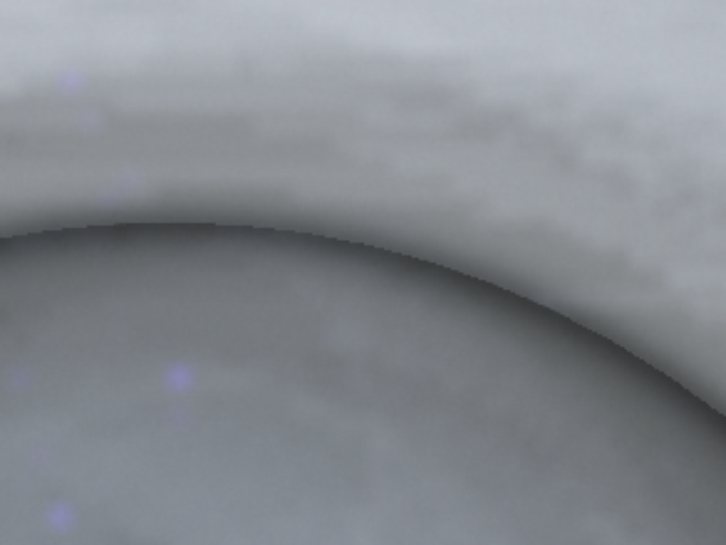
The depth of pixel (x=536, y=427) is 12.7 centimeters.
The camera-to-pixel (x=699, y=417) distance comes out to 12.9 centimeters.
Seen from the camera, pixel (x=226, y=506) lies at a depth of 11.7 centimeters.
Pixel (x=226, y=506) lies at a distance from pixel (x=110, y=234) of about 3.8 centimeters.
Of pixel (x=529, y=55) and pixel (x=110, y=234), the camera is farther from pixel (x=110, y=234).
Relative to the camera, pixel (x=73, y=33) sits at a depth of 11.8 centimeters.
